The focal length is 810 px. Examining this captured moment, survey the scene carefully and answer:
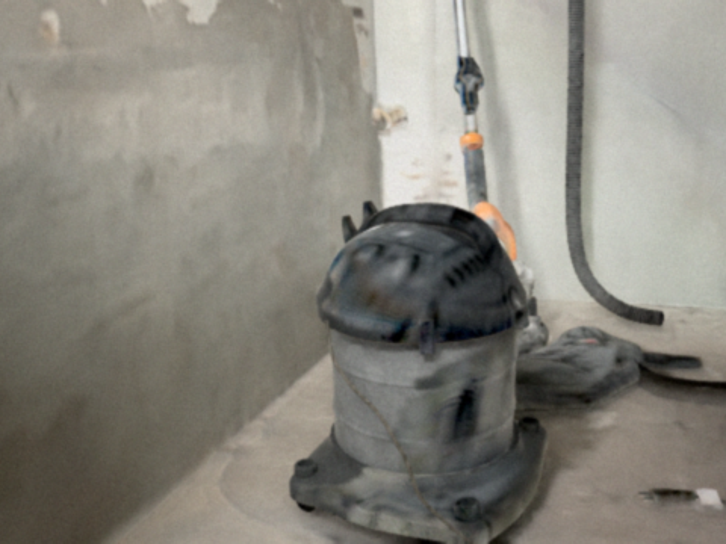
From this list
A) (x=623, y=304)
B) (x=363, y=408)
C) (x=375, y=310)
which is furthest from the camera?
(x=623, y=304)

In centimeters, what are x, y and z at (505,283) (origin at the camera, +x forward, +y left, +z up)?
(114.1, -20.3, -1.6)

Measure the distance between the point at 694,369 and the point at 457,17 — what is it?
3.124 feet

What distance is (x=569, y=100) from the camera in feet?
6.301

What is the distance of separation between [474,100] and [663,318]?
2.357 feet

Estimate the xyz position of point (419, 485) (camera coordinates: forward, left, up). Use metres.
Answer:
(1.158, -0.082, -0.308)

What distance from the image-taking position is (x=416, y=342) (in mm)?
1084

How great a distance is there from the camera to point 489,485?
117.2cm

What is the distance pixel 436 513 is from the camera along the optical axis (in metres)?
1.101

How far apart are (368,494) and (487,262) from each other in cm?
38.1

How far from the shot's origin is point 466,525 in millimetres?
1103

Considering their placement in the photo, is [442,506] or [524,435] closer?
[442,506]

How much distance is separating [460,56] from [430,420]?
3.353 feet

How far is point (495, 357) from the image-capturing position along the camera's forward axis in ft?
3.755

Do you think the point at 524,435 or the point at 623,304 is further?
the point at 623,304

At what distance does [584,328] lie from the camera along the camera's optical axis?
1.830m

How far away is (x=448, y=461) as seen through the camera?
116.0cm
